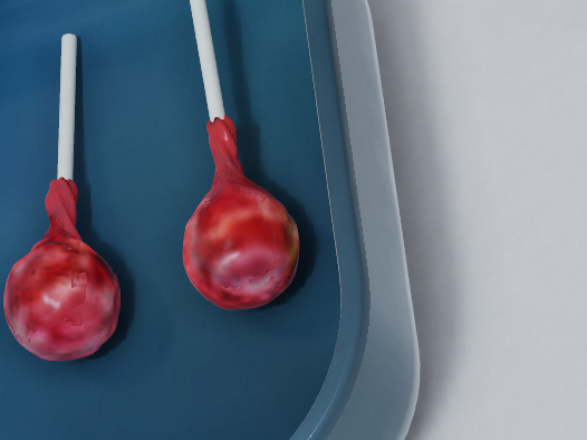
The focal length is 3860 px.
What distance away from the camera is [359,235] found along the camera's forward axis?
81.1 cm

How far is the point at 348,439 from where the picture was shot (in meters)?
0.82

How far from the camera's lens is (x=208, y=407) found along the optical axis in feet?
2.90

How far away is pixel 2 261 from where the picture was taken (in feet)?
3.02

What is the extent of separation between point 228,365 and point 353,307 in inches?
3.37

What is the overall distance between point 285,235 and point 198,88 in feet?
0.19

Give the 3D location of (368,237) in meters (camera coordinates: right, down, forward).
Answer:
(0.016, 0.004, 0.834)

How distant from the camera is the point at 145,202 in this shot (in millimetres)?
906

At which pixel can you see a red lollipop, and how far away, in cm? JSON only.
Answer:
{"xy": [233, 249], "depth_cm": 86.2}

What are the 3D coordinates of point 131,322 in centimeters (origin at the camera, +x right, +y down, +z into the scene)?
(-3.8, 2.4, 89.9)

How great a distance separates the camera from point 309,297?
87.9 centimetres

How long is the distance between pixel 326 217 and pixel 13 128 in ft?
0.30

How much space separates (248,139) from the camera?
0.90 meters

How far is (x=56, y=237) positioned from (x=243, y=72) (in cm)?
5.9

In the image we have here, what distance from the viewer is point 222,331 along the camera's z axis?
0.89 meters
